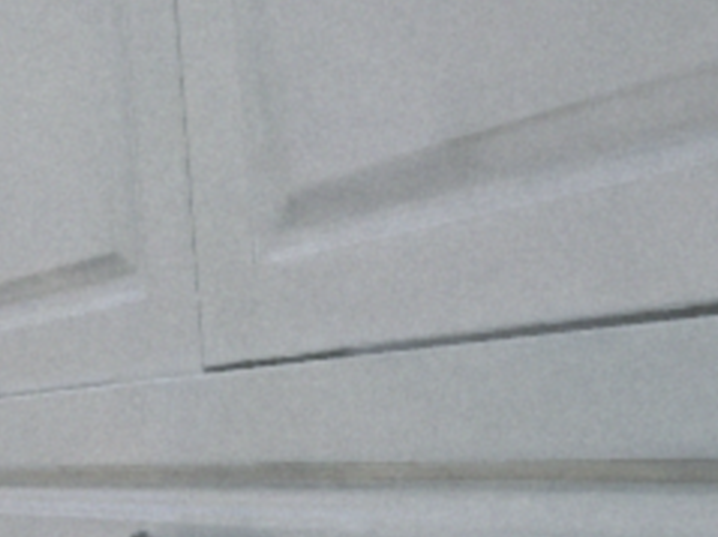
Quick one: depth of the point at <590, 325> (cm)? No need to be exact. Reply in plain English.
About 49 centimeters.
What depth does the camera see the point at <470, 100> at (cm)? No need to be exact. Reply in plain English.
Roughly 53 centimeters from the viewpoint.
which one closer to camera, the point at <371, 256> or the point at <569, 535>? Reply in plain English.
That would be the point at <569, 535>.
